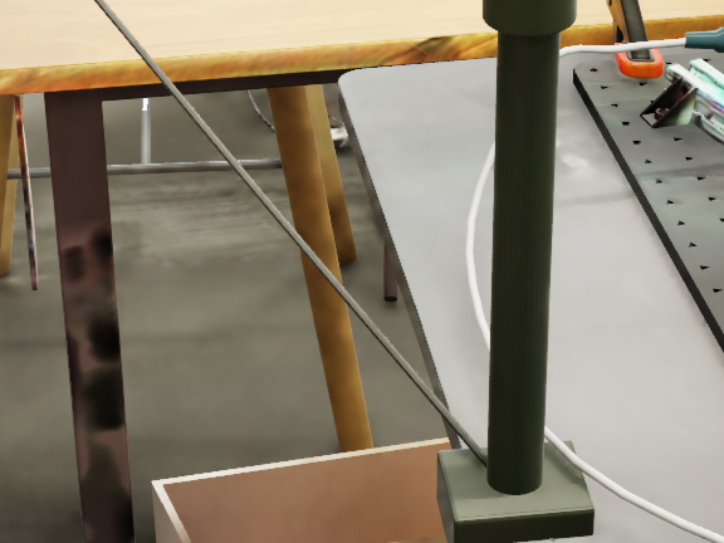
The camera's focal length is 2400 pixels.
How far away does the spot at pixel <588, 174> sit from the point where this was shot, in m? -> 1.47 meters
distance camera the spot at pixel <50, 133>
In m, please. -> 1.69 meters
Could you work out the distance between the spot at pixel <588, 174> and the spot at pixel <479, 116>, in m? -> 0.10 meters
From the camera, how far is the spot at pixel <455, 294>, in m? -> 1.36 meters
How far away from the viewer does the spot at pixel <705, 358> sit, in m? -> 1.30 meters
What's the extra depth of the spot at pixel <479, 116> beyond the spot at pixel <712, 479>, in m? -> 0.34 meters
What's the 3D distance the spot at pixel <705, 358> to the spot at pixel <712, 479>, in m? -> 0.11 meters
